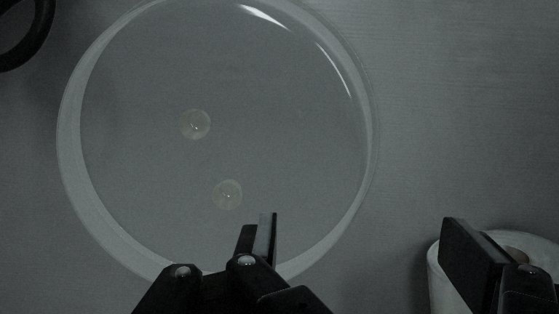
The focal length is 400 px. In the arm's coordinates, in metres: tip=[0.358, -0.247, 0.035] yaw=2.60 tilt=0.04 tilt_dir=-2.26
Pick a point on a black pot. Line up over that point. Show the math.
Black pot: at (27, 51)
Spot straight below the gripper: (327, 163)
Offset right in the image ~ -0.171 m
Offset up in the image ~ 0.069 m
Image right, in the arm's axes = (cos(yaw), sin(yaw)) = (cos(2.60), sin(2.60)) = (-0.857, 0.516)
Image up, in the arm's axes = (-sin(yaw), cos(yaw)) = (-0.516, -0.857)
Move = offset right * image right + offset up * image up = -0.171 * (-0.857, 0.516) + 0.069 * (-0.516, -0.857) = (0.111, -0.147) m
Target = tip + move = (0.358, -0.247) + (0.111, -0.147) = (0.469, -0.394) m
Distance to move = sqrt(0.111**2 + (-0.147)**2) = 0.184 m
Already lined up (within 0.02 m)? 0.184 >= 0.02, so no
